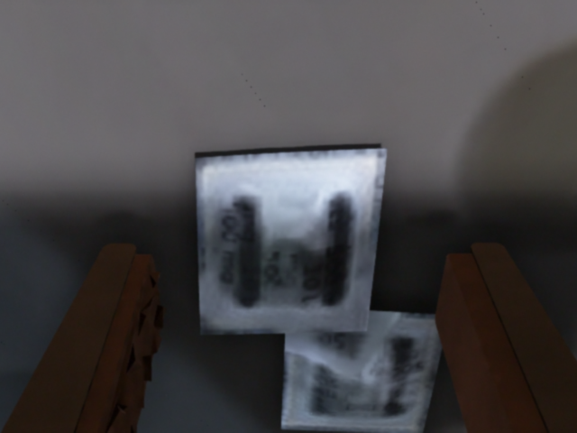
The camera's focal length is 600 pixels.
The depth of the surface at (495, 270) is 7 cm.
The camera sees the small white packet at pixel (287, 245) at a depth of 8 cm.
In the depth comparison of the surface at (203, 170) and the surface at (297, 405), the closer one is the surface at (203, 170).
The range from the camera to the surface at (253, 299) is 9 cm.
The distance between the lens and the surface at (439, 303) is 8 cm.
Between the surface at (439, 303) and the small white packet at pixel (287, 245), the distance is 2 cm.
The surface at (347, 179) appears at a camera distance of 8 cm.
